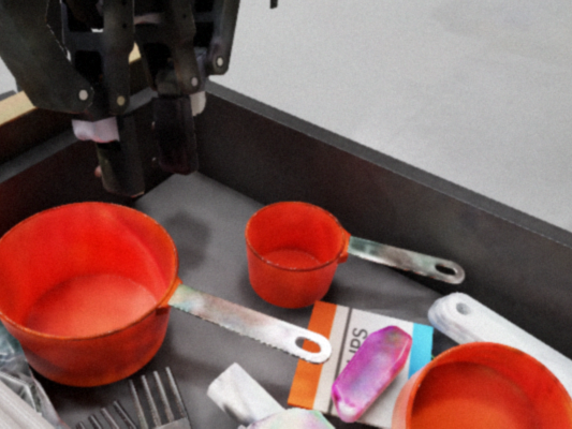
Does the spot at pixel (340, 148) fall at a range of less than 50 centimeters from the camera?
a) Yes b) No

a

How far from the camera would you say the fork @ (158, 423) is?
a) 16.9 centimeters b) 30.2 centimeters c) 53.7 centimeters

b

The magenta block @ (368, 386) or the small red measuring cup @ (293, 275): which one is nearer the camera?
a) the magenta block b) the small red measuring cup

a

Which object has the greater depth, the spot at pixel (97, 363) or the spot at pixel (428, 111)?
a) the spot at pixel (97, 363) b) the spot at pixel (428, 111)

b

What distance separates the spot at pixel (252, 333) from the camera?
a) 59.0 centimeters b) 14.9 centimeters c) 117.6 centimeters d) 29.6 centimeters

d

